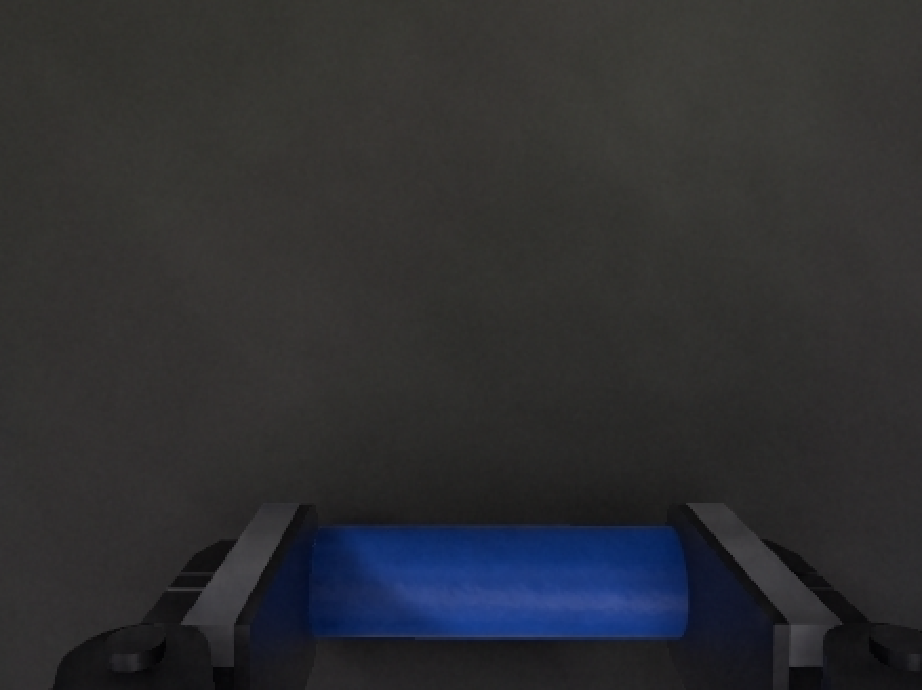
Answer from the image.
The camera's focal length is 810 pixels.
Q: What size is the thin blue cylinder at (607, 579) along its longest edge in centimeters? Roughly is fine. Digits only.
A: 5
